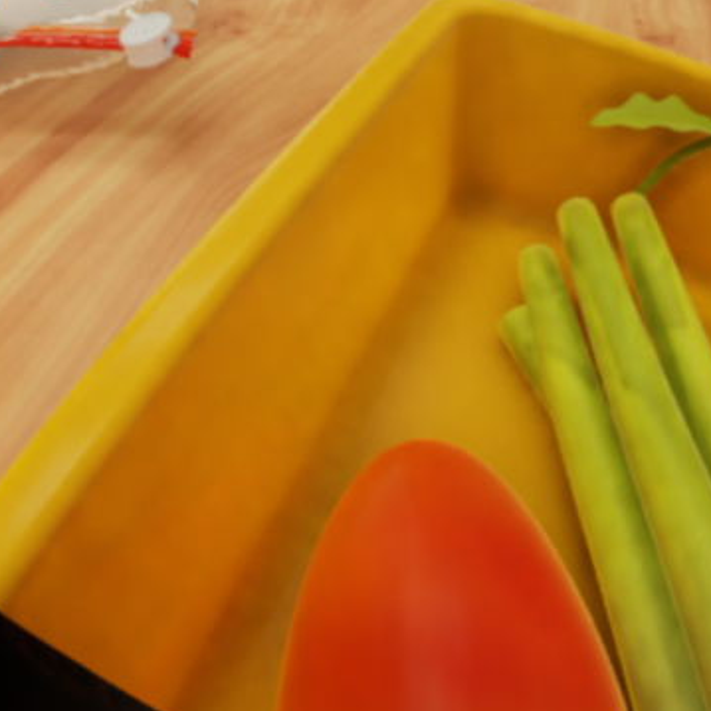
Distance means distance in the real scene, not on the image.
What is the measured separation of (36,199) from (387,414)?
130 millimetres

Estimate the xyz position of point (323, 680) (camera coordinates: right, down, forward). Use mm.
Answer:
(-5, 44, 95)

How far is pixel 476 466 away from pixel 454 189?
0.388ft

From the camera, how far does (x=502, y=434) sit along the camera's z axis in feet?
0.56

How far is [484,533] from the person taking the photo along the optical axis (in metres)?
0.11

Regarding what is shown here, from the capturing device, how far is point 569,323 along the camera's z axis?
17.2cm

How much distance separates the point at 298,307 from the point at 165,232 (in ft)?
0.30

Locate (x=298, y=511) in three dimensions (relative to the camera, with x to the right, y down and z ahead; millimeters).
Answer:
(-12, 33, 153)

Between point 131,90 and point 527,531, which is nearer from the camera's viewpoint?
point 527,531

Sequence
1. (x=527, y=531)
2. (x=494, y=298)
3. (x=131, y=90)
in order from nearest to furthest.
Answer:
(x=527, y=531) < (x=494, y=298) < (x=131, y=90)

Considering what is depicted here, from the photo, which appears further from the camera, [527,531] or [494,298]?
[494,298]

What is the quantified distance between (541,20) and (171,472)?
15.9 centimetres

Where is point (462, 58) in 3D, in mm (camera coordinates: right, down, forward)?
(29, -83, 194)

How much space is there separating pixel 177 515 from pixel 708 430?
10.6cm

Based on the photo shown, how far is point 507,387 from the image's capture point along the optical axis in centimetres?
18.1

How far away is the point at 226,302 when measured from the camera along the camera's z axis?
0.363 feet

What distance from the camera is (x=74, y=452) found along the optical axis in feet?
0.29

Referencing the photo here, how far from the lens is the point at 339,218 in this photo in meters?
0.14

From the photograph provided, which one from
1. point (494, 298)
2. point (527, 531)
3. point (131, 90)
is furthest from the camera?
point (131, 90)

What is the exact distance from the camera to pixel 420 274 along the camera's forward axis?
20.2 centimetres

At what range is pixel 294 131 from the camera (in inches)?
9.80

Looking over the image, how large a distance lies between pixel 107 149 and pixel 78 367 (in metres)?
0.09
